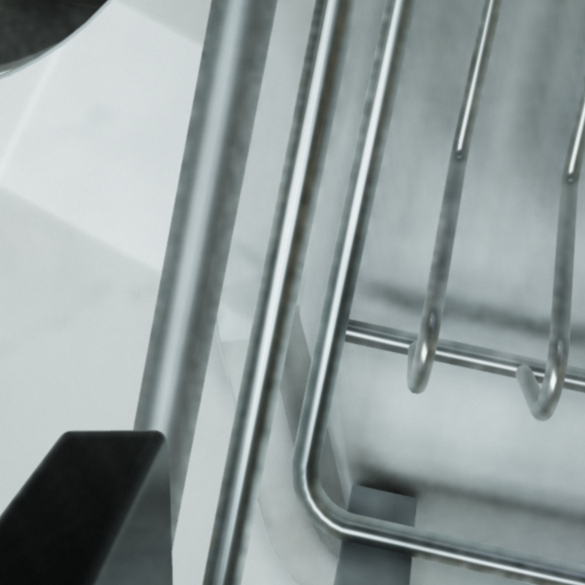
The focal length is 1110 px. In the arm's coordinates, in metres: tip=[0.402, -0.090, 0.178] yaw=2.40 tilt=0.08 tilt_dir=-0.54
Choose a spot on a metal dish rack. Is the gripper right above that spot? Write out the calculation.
Metal dish rack: at (389, 545)
Where the gripper would land: (449, 220)
Error right in the picture ~ -0.012 m
Error up in the picture ~ -0.075 m
Picture right, in the arm's axes = (cos(yaw), sin(yaw)) = (cos(2.40), sin(2.40)) = (-0.737, 0.675)
Picture up, in the arm's axes = (-sin(yaw), cos(yaw)) = (-0.675, -0.737)
Move = error right * picture right + error up * picture up = -0.012 * (-0.737, 0.675) + (-0.075) * (-0.675, -0.737) = (0.059, 0.047) m
Target = tip + move = (0.402, -0.090) + (0.059, 0.047) = (0.461, -0.043) m
Distance to move = sqrt(0.059**2 + 0.047**2) = 0.075 m
Lined up (within 0.02 m)? 0.075 >= 0.02, so no
